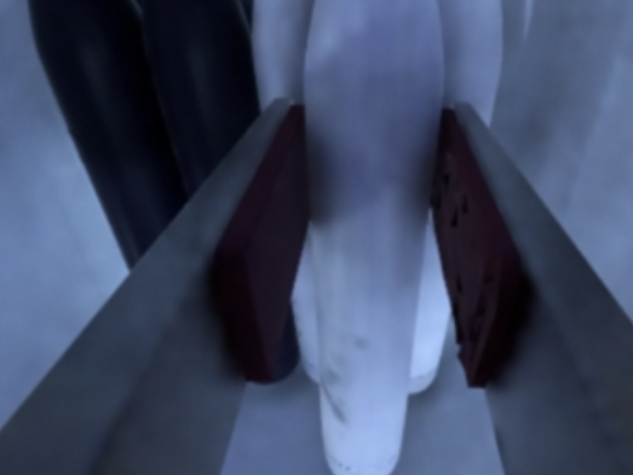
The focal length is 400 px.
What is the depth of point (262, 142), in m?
0.057
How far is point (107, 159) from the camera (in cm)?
9.4
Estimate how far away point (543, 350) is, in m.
0.033
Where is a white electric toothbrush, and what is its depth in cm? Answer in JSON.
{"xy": [398, 76], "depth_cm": 5.7}
